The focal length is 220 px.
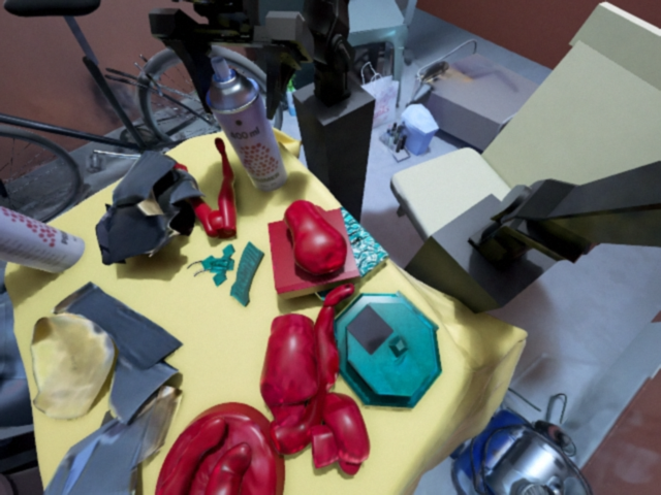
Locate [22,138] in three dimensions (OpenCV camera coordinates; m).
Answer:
(-1.378, -0.487, 1.003)

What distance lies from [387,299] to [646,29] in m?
0.746

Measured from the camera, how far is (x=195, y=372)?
0.996 ft

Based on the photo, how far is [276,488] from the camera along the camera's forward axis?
24.0cm

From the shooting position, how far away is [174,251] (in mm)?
379

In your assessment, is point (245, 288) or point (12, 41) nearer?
point (245, 288)

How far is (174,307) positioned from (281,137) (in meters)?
0.426

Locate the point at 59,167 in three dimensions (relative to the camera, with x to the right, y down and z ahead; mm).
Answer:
(-1657, -489, 1371)

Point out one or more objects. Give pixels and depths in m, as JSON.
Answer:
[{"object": "crumpled dark grey sheet", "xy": [137, 207], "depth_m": 0.348}, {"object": "bicycle", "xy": [161, 61], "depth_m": 0.835}, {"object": "spray can", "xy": [24, 231], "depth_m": 0.316}, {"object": "jagged blue-grey sheet", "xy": [103, 460], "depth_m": 0.251}]

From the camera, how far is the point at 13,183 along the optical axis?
129.6 cm

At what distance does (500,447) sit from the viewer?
0.719 meters

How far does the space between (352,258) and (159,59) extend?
1.105m

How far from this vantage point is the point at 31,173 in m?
1.314

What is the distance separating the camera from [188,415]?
11.21 inches

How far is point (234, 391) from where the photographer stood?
0.292 m

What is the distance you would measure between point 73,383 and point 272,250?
1.046ft

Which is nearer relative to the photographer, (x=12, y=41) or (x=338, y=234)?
(x=338, y=234)
